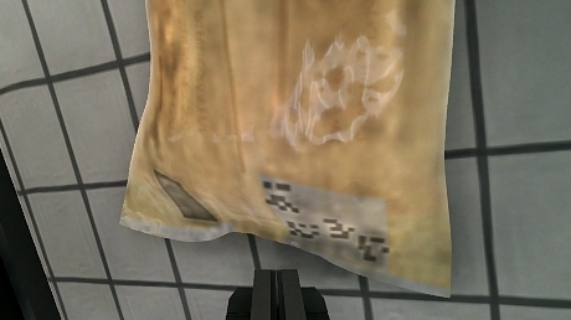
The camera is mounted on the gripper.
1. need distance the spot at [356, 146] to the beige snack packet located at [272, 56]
3 cm
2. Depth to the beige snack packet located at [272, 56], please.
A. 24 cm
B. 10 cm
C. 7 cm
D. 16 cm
C. 7 cm
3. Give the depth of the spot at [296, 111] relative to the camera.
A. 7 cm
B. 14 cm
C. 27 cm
A. 7 cm
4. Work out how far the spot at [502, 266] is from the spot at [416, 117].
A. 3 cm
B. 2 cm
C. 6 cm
C. 6 cm
